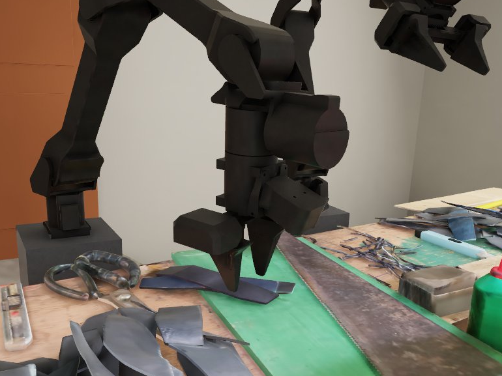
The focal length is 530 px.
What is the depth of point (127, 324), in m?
0.421
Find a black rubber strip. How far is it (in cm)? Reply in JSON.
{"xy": [192, 274], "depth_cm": 65.4}
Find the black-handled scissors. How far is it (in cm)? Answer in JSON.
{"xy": [115, 300], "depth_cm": 59.6}
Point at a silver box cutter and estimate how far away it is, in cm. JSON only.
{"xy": [13, 296], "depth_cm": 58.3}
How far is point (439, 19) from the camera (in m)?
0.759
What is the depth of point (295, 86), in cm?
52.2
